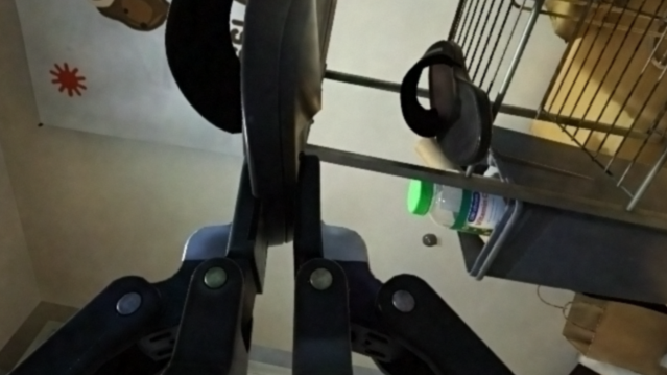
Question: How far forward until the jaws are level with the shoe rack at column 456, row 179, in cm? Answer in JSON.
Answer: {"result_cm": 23.4}

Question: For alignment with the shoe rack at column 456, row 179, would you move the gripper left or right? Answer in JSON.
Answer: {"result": "right"}

